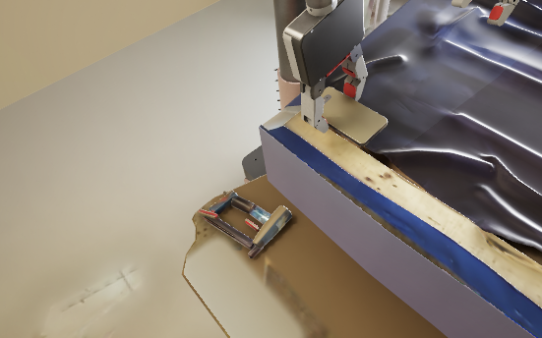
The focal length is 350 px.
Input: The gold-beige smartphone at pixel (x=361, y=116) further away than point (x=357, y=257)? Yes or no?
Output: No.
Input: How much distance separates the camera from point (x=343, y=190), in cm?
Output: ~73.9cm.
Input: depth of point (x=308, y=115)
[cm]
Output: ~69.6cm.
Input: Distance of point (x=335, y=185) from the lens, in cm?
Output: ~74.8cm.
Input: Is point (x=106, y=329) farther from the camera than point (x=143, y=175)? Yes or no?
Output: No.
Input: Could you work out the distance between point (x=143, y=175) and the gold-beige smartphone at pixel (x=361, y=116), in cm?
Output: ~181.3cm.
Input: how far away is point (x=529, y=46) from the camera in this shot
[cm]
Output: ~96.2cm.
